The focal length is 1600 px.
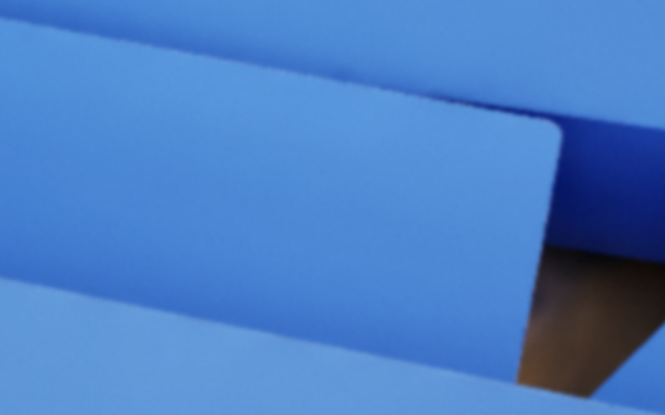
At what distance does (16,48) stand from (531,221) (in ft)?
0.173

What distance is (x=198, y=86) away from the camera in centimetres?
15.3

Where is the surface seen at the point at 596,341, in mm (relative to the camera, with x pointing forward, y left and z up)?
(180, -30, -15)

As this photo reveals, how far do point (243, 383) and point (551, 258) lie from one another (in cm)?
8.1

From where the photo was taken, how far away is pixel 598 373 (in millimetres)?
178

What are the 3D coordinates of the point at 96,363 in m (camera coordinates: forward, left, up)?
(0.111, 0.016, -0.011)

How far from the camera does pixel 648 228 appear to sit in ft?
0.566

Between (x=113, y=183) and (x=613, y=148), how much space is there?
49 mm

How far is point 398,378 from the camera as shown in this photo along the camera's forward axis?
0.109 m

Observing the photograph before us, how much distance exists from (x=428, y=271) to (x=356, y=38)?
0.092 ft

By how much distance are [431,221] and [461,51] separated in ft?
0.068

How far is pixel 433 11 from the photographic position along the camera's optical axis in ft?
0.525

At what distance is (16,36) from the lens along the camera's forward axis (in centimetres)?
15.6

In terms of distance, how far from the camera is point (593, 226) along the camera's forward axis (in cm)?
17.5

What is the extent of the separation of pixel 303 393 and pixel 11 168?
0.052 meters

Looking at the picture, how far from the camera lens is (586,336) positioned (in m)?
0.180

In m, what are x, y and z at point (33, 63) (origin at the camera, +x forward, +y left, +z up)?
(0.155, 0.029, 0.014)

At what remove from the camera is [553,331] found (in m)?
0.181
